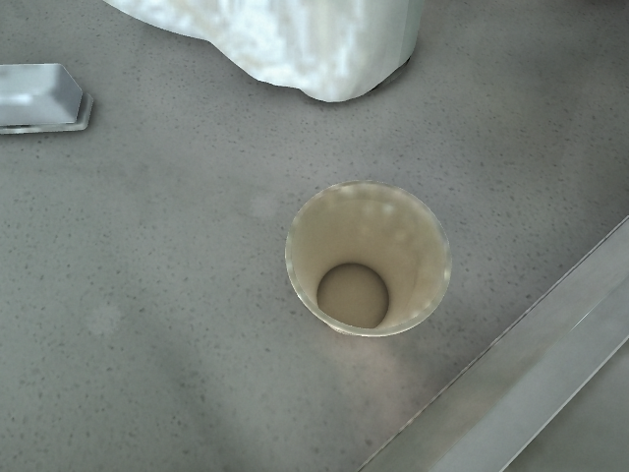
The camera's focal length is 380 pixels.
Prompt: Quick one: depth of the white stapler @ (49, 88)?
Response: The photo places the white stapler @ (49, 88) at a depth of 33 cm.

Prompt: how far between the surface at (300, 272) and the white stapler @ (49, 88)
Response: The distance separating the surface at (300, 272) and the white stapler @ (49, 88) is roughly 29 cm.

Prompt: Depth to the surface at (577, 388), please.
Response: From where the picture was taken, the surface at (577, 388) is about 18 cm away.

